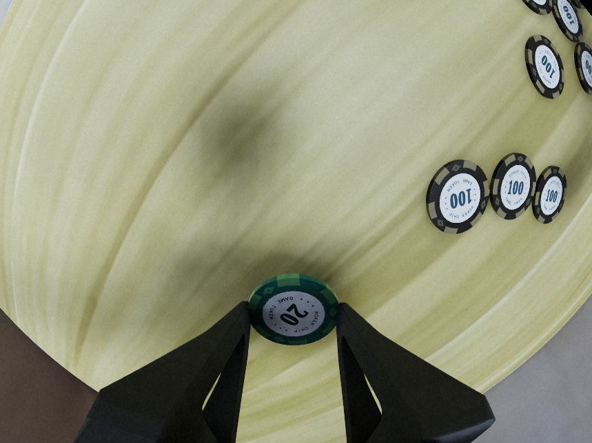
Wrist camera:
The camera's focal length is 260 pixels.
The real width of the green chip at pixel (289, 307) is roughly 3.9cm.
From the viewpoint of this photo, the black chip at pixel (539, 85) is 7.7cm away.
